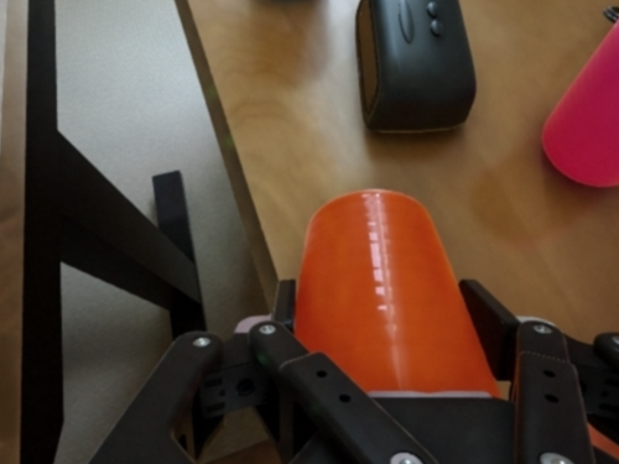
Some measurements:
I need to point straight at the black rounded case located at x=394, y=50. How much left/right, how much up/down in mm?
21 mm to the right / 114 mm up
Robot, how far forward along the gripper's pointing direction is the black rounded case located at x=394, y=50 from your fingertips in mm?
78 mm
